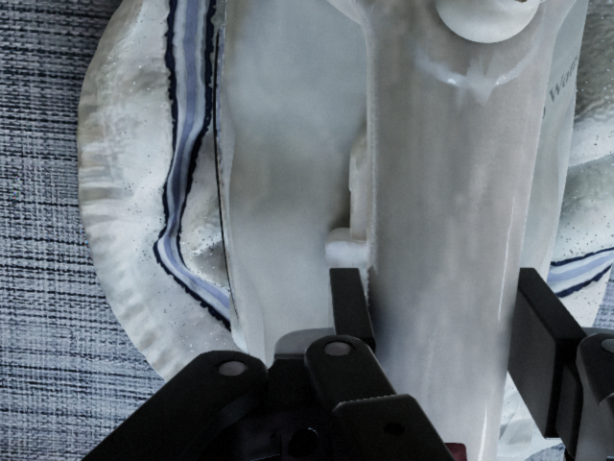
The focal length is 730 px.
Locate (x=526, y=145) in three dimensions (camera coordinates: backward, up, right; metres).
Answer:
(-0.136, 0.016, 0.041)

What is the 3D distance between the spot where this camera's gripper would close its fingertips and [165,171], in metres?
0.124

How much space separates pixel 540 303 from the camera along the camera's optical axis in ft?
0.486

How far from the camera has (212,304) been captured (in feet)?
0.984

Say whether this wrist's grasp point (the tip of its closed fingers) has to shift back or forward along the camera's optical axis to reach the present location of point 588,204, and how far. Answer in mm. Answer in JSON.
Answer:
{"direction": "forward", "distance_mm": 88}

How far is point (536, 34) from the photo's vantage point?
126 mm

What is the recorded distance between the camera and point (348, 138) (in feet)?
0.682

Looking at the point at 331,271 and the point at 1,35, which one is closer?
the point at 331,271

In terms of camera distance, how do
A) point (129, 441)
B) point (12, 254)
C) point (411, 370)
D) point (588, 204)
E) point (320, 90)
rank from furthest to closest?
1. point (12, 254)
2. point (588, 204)
3. point (320, 90)
4. point (411, 370)
5. point (129, 441)

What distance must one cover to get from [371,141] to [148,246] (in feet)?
0.490

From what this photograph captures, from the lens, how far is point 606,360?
0.121 m

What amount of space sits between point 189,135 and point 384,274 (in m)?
0.140

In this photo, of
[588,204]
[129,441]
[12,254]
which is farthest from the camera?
[12,254]

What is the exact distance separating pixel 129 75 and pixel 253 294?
0.085 meters

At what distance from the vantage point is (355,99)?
19.9 centimetres

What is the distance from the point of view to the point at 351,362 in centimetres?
12.1

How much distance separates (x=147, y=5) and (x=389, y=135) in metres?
0.135

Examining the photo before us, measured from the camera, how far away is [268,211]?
0.225 m

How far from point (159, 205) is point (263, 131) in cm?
7.0

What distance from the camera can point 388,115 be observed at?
0.137 m

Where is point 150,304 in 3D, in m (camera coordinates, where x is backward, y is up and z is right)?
(-0.278, -0.029, -0.060)

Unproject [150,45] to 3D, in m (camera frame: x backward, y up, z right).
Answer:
(-0.247, 0.063, -0.053)

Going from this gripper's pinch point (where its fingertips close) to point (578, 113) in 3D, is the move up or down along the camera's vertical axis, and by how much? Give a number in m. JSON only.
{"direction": "up", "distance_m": 0.055}

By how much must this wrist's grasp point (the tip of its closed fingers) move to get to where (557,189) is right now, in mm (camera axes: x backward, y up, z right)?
(-61, 30, 51)

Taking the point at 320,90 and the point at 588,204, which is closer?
the point at 320,90

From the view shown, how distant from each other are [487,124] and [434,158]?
0.011 metres

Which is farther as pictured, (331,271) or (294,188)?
(294,188)
